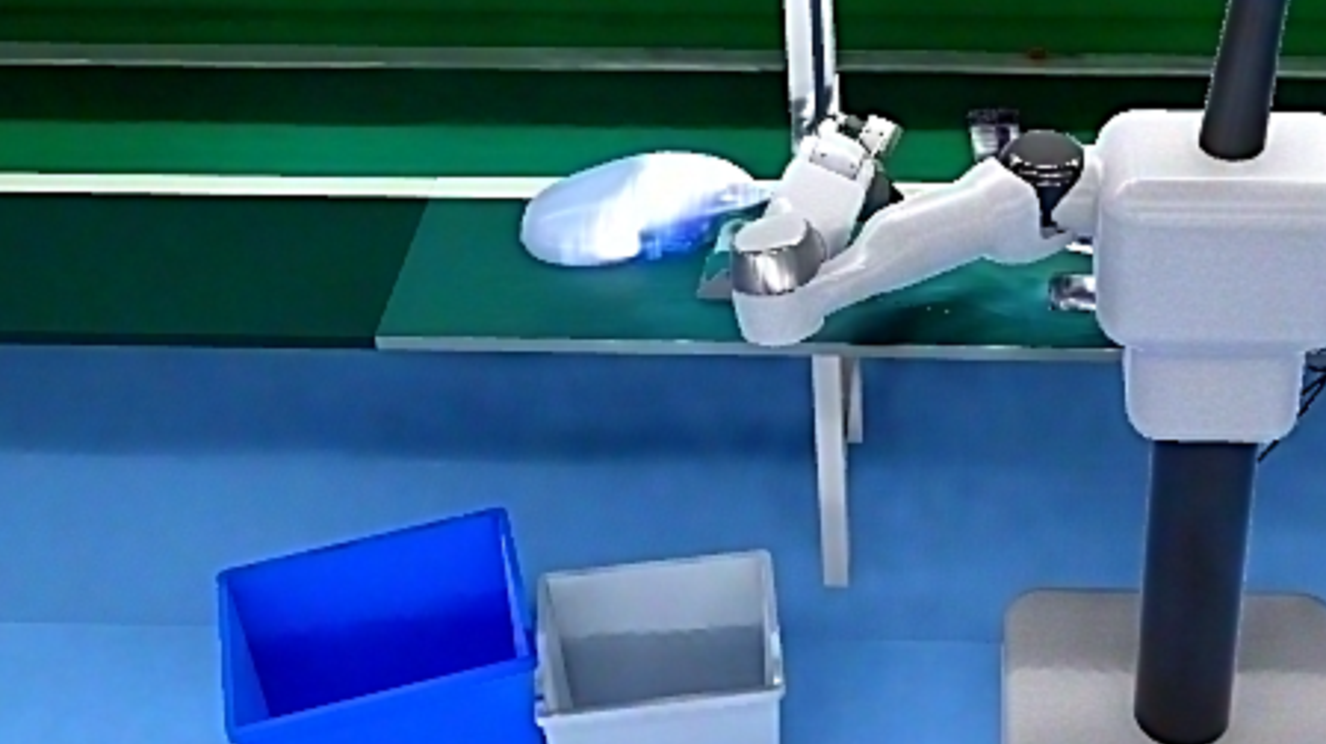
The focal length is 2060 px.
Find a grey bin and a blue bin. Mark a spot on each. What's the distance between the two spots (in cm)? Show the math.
Grey bin: at (645, 736), depth ≈ 277.7 cm
Blue bin: at (420, 730), depth ≈ 273.8 cm
Gap across the image ≈ 29.3 cm
Depth gap = 277.7 − 273.8 = 3.9 cm
Distance = √(gap across the image² + depth gap²) = √(29.3² + 3.9²) = 29.6 cm
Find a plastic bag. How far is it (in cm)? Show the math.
Pixel: (624, 222)
Edge pixels: (639, 156), (652, 259)
Size in the image = √((652 − 639)² + (259 − 156)²) = 104 px
Physical size ≈ 14.8 cm
Distance from the camera = focal length × physical size / size in the image = 2060 × 14.8 / 104 = 293.2 cm
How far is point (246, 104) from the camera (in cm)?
314.4
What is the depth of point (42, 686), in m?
3.176
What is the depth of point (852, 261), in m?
2.175
